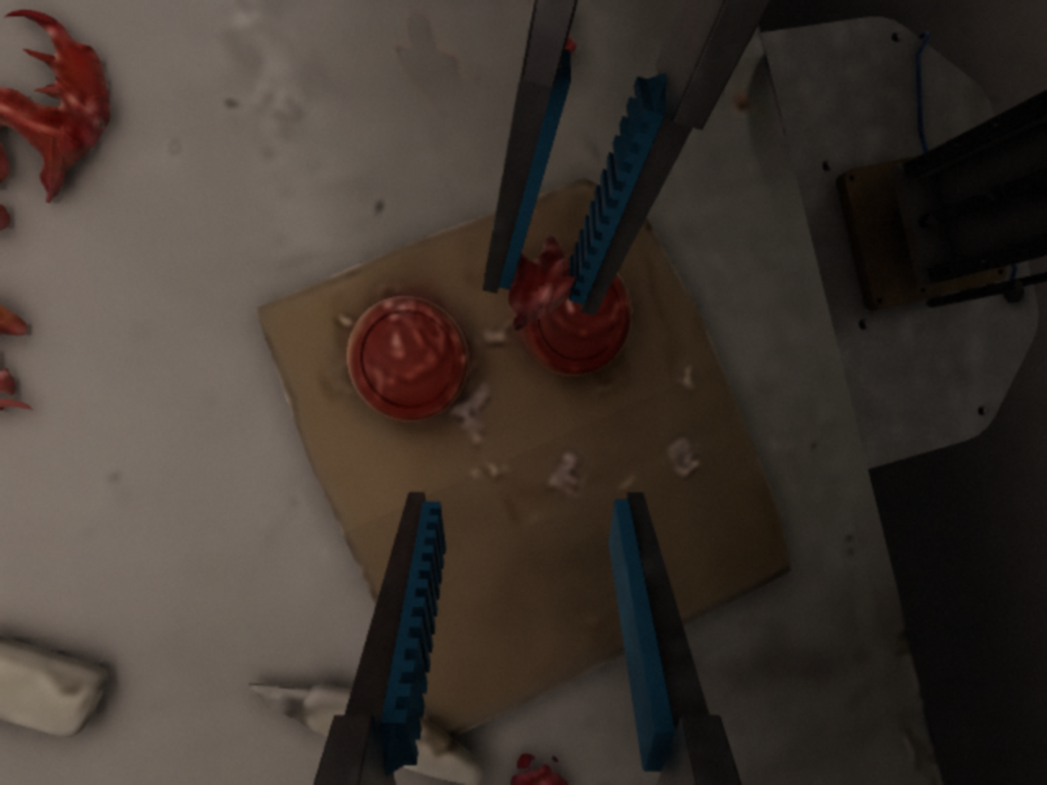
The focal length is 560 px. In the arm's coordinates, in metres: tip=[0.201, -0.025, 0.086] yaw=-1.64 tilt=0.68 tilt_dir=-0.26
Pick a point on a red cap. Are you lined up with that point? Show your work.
Red cap: at (419, 365)
Spot straight below the gripper: (494, 480)
Gap right in the picture ≈ -0.026 m
Gap up in the picture ≈ 0.040 m
Picture right, in the arm's axes = (cos(yaw), sin(yaw)) = (cos(-1.64), sin(-1.64)) = (-0.069, -0.998)
Picture up, in the arm's axes = (-sin(yaw), cos(yaw)) = (0.998, -0.069)
Move = gap right * picture right + gap up * picture up = -0.026 * (-0.069, -0.998) + 0.040 * (0.998, -0.069) = (0.042, 0.023) m
New position = tip + move = (0.201, -0.025) + (0.042, 0.023) = (0.243, -0.002) m
Length of the move = sqrt(0.042^2 + 0.023^2) = 0.048 m
Lined up (within 0.02 m)? 0.048 >= 0.02, so no
